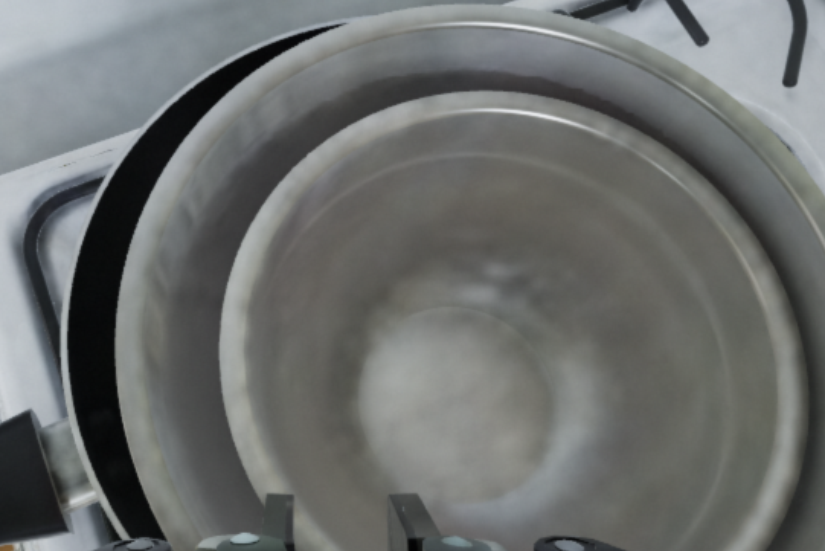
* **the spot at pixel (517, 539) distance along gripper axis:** 118 millimetres.
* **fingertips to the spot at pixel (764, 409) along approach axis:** 63 millimetres.
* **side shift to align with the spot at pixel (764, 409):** 134 millimetres right.
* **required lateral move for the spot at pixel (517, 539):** Right.
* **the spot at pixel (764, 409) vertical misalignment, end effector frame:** 18 millimetres up.
